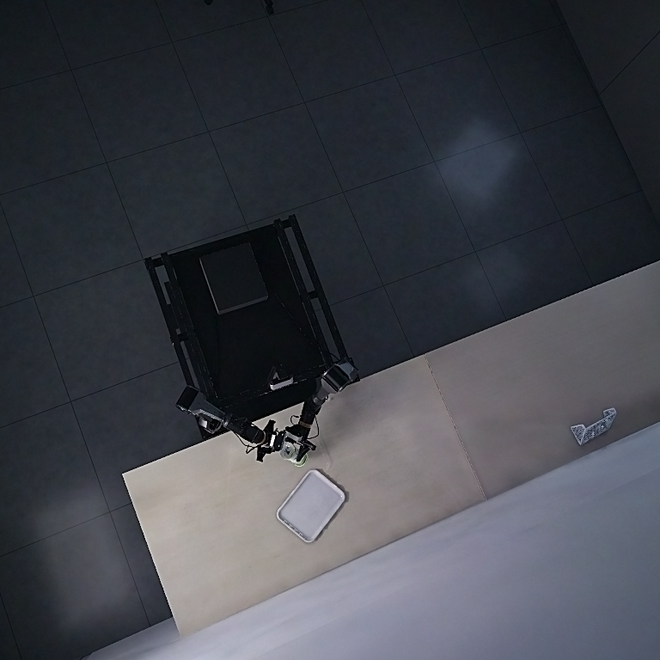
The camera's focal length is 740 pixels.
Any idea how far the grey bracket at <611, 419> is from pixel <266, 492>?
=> 1.58m
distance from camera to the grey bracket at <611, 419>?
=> 3.33m
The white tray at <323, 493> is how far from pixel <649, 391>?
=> 1.62m
